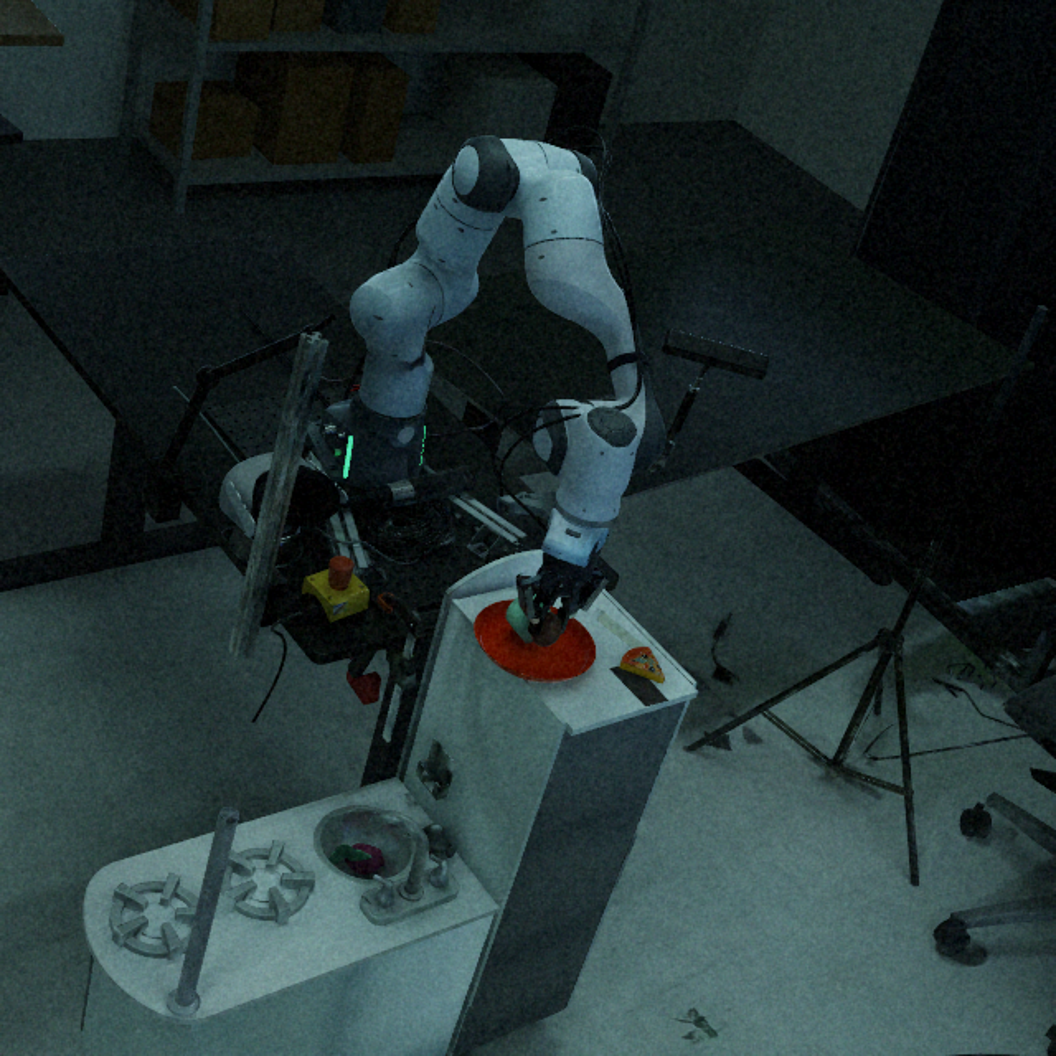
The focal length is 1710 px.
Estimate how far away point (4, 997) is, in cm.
276.4
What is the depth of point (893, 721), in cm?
394.4
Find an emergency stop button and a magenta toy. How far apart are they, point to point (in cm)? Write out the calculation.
Emergency stop button: at (337, 598), depth: about 256.4 cm
Magenta toy: at (373, 860), depth: about 262.0 cm
Gap across the image: about 40.7 cm
Depth gap = 262.0 - 256.4 = 5.6 cm
Distance = sqrt(gap across the image^2 + depth gap^2) = sqrt(40.7^2 + 5.6^2) = 41.1 cm
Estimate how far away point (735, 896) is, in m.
3.356
